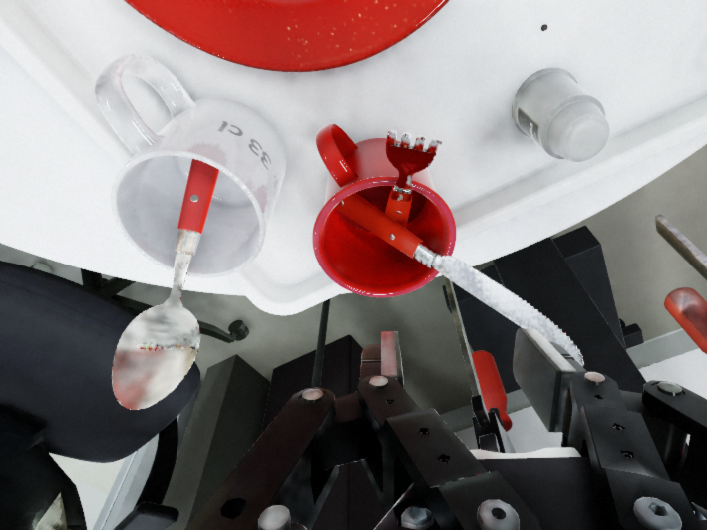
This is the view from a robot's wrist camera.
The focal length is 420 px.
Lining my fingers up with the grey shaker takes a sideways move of 8.1 centimetres right.
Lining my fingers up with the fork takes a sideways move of 1.5 centimetres left.
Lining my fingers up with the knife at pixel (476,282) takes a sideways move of 3.4 centimetres right.
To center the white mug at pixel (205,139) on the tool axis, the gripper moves 12.1 centimetres left and 8.3 centimetres up.
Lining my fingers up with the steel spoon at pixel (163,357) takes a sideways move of 15.1 centimetres left.
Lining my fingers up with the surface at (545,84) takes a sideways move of 7.9 centimetres right.
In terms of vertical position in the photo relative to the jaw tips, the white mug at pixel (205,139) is further up.
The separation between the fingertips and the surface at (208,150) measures 16.1 centimetres.
